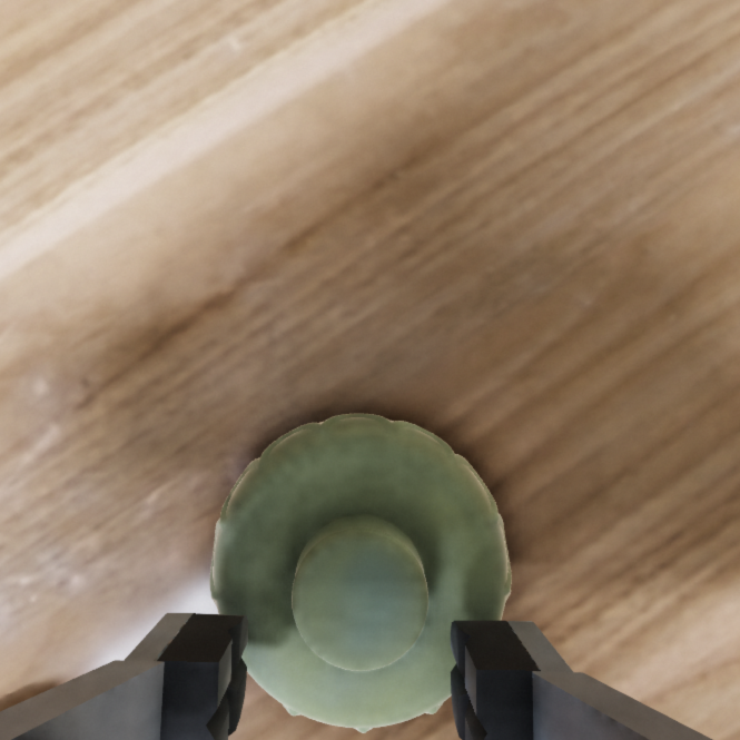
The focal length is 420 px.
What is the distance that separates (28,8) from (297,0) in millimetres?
75

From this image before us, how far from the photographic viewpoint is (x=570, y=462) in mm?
108

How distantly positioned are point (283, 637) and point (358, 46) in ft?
0.48

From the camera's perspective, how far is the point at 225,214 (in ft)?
0.36

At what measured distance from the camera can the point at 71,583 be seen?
0.338 ft

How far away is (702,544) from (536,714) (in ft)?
0.24

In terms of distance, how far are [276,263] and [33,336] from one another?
6.6 cm

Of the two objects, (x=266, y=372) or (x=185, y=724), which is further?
(x=266, y=372)

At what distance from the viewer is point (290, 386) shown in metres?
0.11

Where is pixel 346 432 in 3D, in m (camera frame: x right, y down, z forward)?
(-0.005, 0.013, 0.091)

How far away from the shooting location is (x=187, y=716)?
0.06 m

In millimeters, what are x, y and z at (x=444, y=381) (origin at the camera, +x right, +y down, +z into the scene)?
(19, 3, 108)

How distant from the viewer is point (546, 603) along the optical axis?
0.11 metres

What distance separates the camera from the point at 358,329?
10.8cm

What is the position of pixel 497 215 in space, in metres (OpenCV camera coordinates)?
(0.033, -0.041, 0.111)

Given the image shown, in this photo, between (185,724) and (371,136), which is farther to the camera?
(371,136)

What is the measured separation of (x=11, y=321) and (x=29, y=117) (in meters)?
0.06

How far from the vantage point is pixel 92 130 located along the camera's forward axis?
0.11 m

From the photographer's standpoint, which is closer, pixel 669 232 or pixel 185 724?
pixel 185 724

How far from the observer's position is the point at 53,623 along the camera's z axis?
0.336 feet

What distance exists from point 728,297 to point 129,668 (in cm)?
15.0
